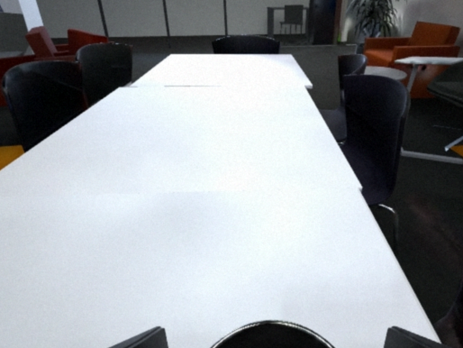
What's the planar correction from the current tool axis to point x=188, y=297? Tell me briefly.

Move the gripper 0.101m left and 0.224m down.

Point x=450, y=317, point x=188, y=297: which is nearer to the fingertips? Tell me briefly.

Pretty sure it's point x=188, y=297.

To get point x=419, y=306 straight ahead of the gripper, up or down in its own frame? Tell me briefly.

It's down in the gripper's frame.

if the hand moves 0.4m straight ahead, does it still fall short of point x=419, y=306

no

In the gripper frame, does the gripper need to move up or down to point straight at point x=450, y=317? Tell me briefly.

It's down in the gripper's frame.

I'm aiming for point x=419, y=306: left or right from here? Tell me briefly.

Pretty sure it's right.

